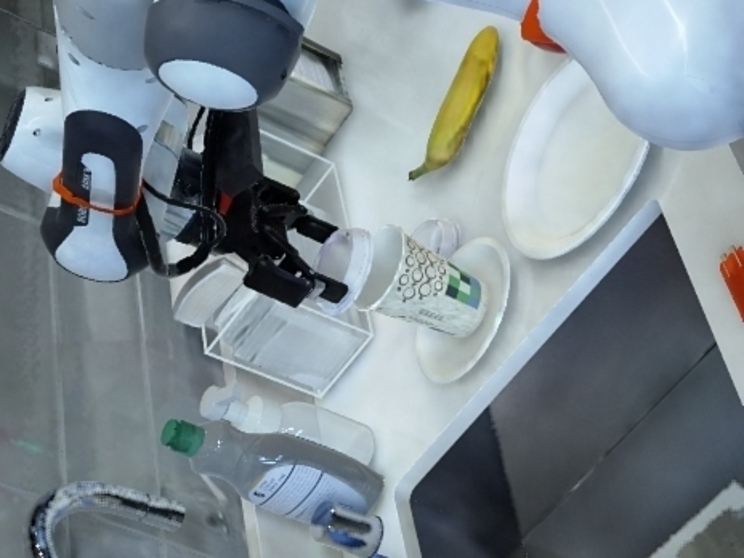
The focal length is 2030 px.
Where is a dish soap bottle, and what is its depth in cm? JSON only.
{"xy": [326, 475], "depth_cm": 197.0}
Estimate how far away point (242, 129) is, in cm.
179.7
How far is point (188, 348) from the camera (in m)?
2.164
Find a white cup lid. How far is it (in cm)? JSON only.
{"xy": [343, 246], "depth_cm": 192.7}
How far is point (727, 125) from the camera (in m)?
1.161
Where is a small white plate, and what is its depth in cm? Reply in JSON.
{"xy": [489, 257], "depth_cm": 198.0}
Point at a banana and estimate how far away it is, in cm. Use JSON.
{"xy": [480, 72], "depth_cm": 209.4}
